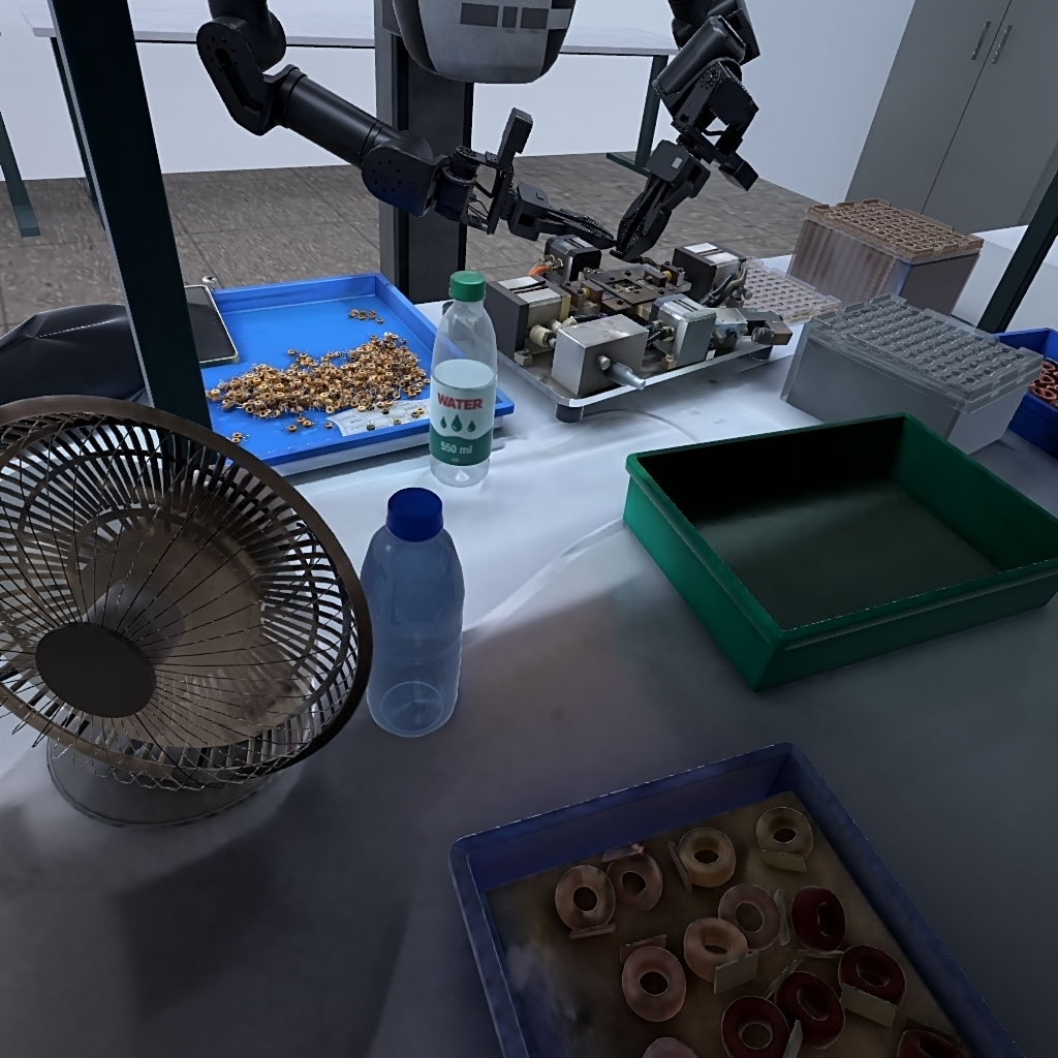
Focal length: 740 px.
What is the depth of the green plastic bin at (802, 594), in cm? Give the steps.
Actual size ≈ 39.6 cm
Opposite edges: (666, 577), (1055, 517)
Apparent size = sqrt((1055 - 666)^2 + (577 - 517)^2) = 394 px
Depth = focal length * actual size / apparent size = 740 * 39.6 / 394 = 74.4 cm
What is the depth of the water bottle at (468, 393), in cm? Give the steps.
Actual size ≈ 6.6 cm
Opposite edges: (430, 391), (495, 395)
Apparent size = sqrt((495 - 430)^2 + (395 - 391)^2) = 65 px
Depth = focal length * actual size / apparent size = 740 * 6.6 / 65 = 75.1 cm
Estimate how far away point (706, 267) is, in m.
1.09
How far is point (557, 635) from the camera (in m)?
0.65
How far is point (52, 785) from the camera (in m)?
0.50
